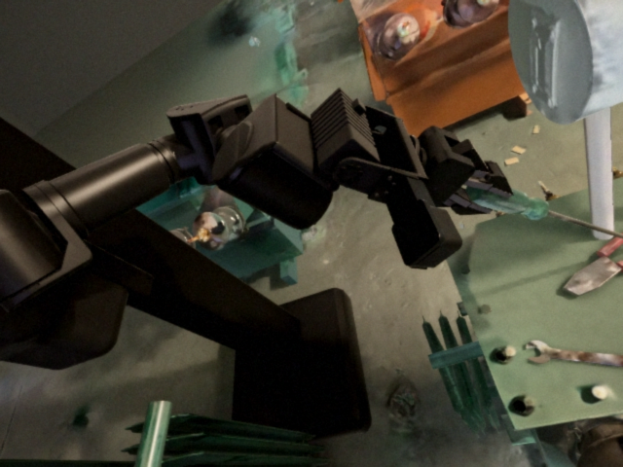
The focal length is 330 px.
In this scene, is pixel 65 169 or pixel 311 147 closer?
pixel 311 147

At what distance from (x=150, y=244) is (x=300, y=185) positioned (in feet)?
2.099

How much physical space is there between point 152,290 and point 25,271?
443 mm

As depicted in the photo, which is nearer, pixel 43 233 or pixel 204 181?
pixel 43 233

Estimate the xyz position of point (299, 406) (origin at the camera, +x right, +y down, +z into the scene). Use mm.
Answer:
(-46, 658, 1260)

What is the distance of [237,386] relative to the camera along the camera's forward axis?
143.0 cm

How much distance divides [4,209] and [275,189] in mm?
339

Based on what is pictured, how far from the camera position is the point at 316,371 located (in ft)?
4.265

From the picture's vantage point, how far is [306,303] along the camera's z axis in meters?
1.491

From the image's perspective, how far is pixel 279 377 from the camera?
1.361m

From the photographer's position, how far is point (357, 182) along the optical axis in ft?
1.006

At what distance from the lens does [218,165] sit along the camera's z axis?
1.120ft

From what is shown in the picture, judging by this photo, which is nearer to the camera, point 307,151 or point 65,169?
point 307,151

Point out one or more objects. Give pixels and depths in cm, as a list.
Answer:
- long green handled screwdriver (531, 211): 43.2 cm
- red handled pliers (597, 269): 55.6 cm
- long wrench (546, 354): 52.8 cm

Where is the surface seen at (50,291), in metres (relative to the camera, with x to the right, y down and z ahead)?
(-0.430, 0.095, 0.544)

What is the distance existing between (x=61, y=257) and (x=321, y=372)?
1.057 meters

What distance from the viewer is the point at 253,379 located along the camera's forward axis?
4.627 ft

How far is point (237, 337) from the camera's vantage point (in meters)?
1.113
